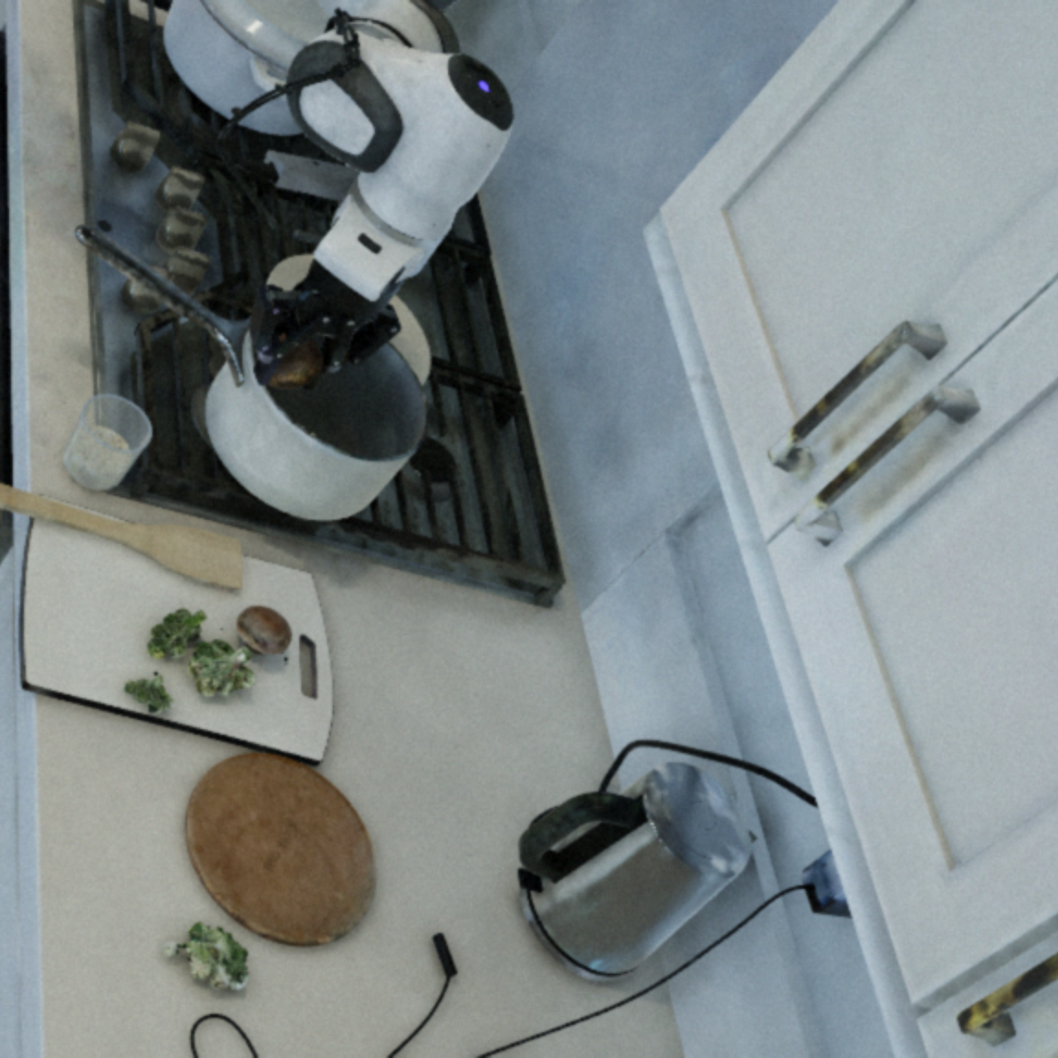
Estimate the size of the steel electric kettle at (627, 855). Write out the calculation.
Real size: about 20.7 cm
Opposite edges: (545, 931), (714, 777)
Size in pixels = sqrt((714 - 545)^2 + (931 - 777)^2) = 229 px
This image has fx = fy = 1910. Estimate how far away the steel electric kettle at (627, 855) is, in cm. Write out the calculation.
Distance from the camera = focal length * real size / size in pixels = 1910 * 20.7 / 229 = 172.7 cm
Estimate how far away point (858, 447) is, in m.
1.298
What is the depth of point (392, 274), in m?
1.553
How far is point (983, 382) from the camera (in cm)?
121.1
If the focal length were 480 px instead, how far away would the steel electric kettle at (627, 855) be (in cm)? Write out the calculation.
Distance from the camera = focal length * real size / size in pixels = 480 * 20.7 / 229 = 43.4 cm
